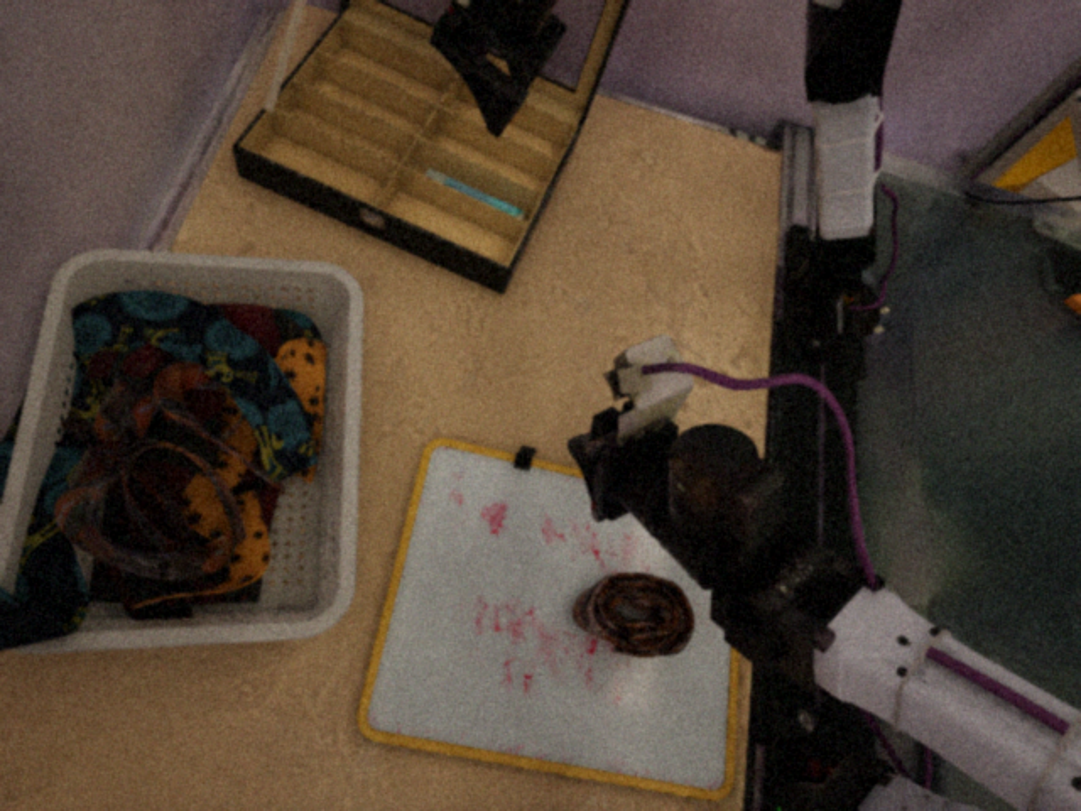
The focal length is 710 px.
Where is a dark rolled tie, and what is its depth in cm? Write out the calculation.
Position in the image: (676, 627)
Edges: (570, 615), (694, 615)
Apparent span = 694 − 570 = 124 px
Physical span ≈ 11.5 cm
Depth = focal length × physical span ÷ apparent span = 710 × 11.5 ÷ 124 = 65.8 cm
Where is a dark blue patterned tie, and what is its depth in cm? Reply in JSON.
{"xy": [293, 445], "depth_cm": 62.3}
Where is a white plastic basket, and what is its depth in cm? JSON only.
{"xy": [336, 512], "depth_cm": 61.3}
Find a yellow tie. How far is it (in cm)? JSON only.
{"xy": [259, 553], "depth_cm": 61.7}
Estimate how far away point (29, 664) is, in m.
0.595
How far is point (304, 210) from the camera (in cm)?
82.5
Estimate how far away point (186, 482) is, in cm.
63.9
